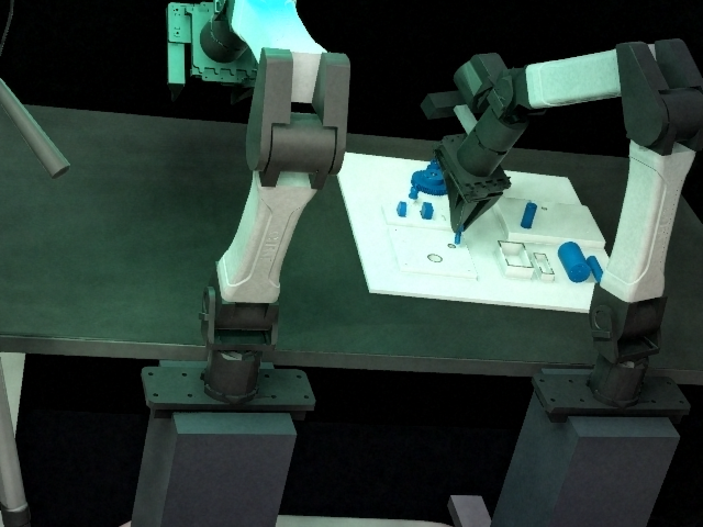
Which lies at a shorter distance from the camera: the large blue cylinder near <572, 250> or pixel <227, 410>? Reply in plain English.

It looks like pixel <227, 410> is nearer.

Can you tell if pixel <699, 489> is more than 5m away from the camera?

No

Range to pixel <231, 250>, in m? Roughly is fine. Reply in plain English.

Looks like 1.8m.

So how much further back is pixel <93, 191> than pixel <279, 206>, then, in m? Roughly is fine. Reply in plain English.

It's 0.5m deeper.

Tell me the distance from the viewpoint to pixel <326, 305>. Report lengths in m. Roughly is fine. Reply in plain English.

Somewhere near 2.1m.

